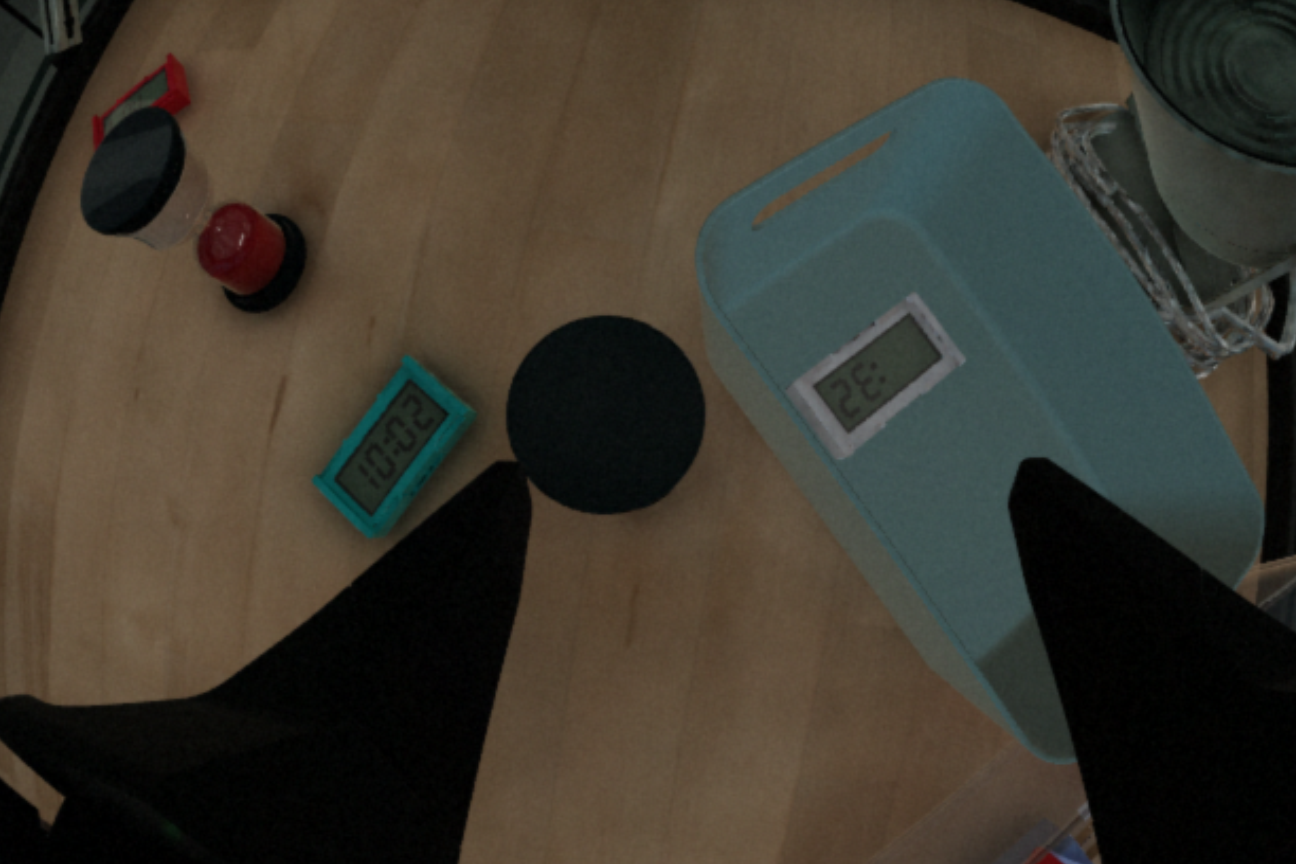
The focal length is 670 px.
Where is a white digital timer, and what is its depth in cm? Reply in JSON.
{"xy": [896, 356], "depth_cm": 24.5}
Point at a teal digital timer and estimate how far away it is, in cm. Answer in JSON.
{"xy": [367, 462], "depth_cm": 22.7}
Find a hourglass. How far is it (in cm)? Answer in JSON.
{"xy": [147, 178], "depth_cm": 14.7}
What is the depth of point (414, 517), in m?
0.239
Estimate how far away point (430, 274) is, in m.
0.254
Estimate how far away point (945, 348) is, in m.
0.247
